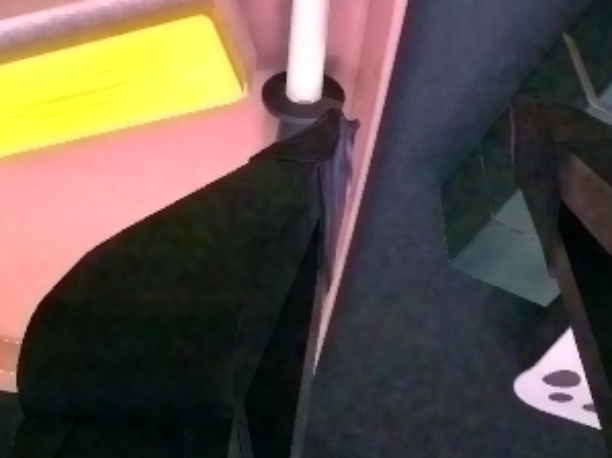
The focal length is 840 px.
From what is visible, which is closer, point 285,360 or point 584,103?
point 285,360

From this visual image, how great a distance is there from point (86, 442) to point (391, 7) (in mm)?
166

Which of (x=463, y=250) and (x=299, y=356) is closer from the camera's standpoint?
(x=299, y=356)

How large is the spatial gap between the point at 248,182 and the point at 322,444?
11.20 inches

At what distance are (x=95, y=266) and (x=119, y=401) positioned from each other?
16mm

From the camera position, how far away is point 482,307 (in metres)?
0.314

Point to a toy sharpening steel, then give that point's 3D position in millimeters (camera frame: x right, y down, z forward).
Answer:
[303, 90], at (0, -38, 229)

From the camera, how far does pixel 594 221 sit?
0.109 metres

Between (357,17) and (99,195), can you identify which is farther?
(99,195)

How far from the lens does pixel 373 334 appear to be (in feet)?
1.070

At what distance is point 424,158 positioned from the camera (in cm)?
26.7

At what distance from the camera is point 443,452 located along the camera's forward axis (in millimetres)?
379

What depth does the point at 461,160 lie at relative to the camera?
0.875 ft

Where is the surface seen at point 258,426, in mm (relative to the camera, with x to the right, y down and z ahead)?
(-6, 26, 113)

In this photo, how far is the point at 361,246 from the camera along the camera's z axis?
0.295 meters

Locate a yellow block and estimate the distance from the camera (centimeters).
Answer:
[80,103], 21.5 centimeters

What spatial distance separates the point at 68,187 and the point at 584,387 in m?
0.186

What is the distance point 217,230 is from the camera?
9.7 cm

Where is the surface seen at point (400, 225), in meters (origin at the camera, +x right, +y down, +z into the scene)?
(0.032, -0.001, 0.287)
